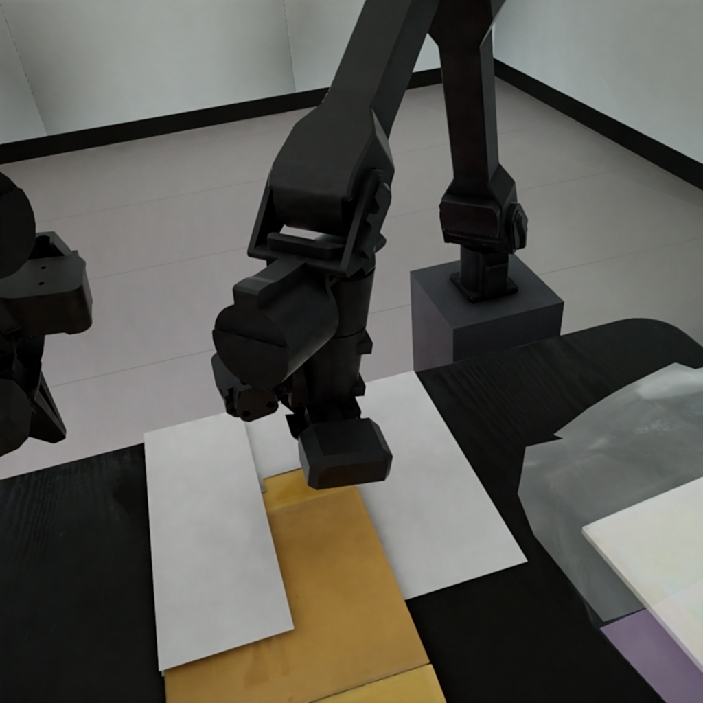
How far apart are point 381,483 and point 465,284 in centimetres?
31.7

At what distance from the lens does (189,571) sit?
0.527m

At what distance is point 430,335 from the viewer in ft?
2.815

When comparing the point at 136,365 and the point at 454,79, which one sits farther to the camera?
the point at 136,365

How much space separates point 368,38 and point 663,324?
18.42 inches

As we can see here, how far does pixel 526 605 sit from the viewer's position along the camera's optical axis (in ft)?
1.610

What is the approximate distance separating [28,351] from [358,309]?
0.227 m

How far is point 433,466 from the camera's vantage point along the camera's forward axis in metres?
0.602

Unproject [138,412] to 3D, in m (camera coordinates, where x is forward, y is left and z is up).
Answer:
(1.826, 0.573, -0.163)

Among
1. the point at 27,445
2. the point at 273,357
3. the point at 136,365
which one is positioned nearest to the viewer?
the point at 273,357

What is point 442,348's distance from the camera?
82.2cm

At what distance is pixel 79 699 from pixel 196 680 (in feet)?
0.265

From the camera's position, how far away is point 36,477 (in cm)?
63.5

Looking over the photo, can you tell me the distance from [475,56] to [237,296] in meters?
0.342

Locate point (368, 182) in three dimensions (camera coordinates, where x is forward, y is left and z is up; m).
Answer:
(0.423, -0.010, 0.105)

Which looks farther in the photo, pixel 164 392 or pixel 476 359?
pixel 164 392

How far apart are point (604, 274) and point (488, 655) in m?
1.888

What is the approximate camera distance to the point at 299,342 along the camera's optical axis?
40.9cm

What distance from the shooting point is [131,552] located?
0.557 m

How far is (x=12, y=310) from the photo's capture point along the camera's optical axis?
40.7cm

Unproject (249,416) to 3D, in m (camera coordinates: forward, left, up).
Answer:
(0.485, 0.073, -0.046)

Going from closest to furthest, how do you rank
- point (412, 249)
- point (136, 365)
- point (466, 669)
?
point (466, 669)
point (136, 365)
point (412, 249)

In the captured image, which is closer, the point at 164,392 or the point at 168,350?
the point at 164,392
